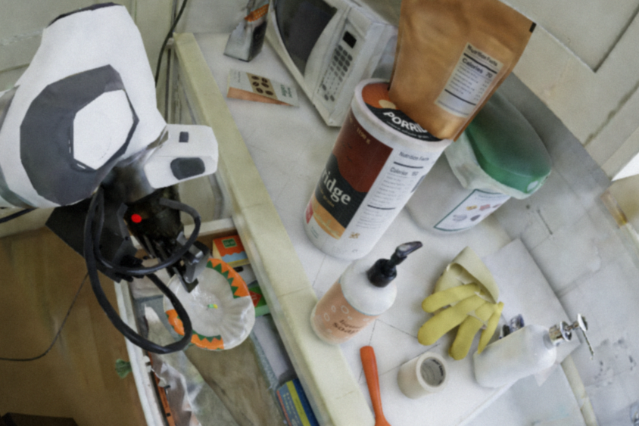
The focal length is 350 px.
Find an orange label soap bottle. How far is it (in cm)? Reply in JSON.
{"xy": [341, 316], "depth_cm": 39.1}
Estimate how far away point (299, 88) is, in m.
0.774
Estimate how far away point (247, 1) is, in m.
0.797
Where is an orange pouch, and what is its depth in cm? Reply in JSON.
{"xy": [457, 60], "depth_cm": 28.2}
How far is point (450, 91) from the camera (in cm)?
30.9
